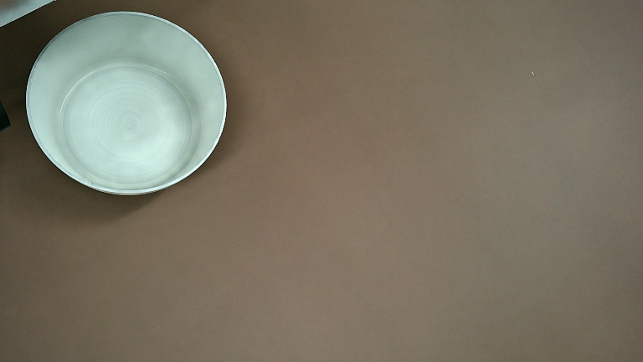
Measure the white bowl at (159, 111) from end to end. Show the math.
Actual size ≈ 12.0 cm
Edge pixels: (26, 103), (225, 103)
Size in pixels = 225 - 26 = 199 px
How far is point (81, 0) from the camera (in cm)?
53.7
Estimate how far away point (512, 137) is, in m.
0.590
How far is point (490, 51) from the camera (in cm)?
60.6
